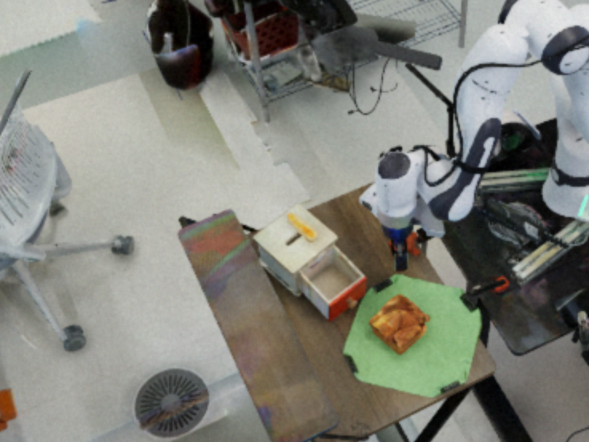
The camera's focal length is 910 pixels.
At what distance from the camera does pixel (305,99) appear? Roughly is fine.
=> 12 feet
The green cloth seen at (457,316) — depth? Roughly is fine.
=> 7 feet
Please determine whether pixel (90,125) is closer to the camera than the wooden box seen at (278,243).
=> no
